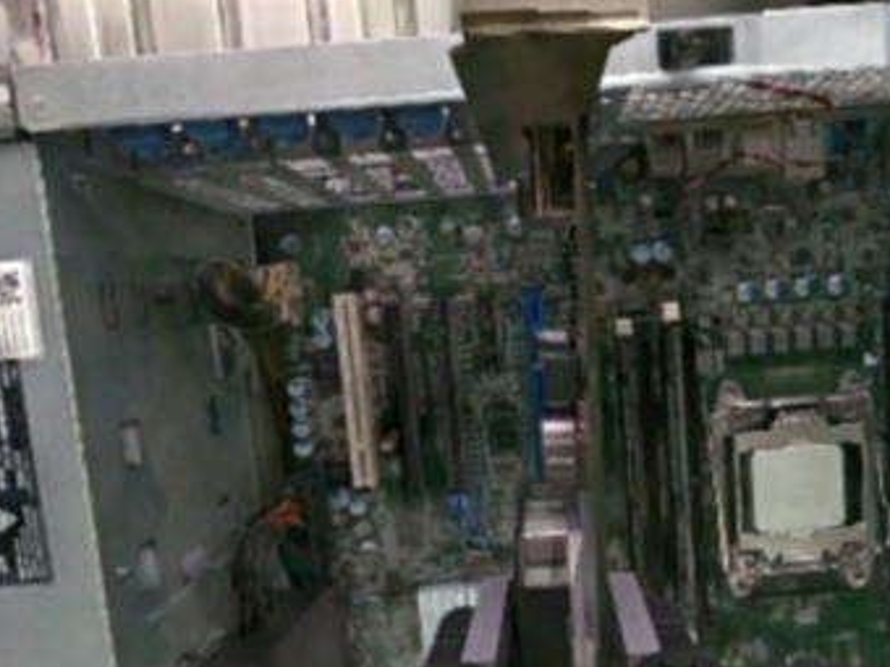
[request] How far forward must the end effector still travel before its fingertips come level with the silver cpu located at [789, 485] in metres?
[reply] 0.213
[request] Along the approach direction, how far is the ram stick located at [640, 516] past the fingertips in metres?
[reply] 0.187
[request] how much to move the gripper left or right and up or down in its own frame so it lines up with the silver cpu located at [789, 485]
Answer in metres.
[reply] right: 0.108 / down: 0.024
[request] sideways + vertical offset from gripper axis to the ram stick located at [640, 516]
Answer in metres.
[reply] right: 0.037 / down: 0.031
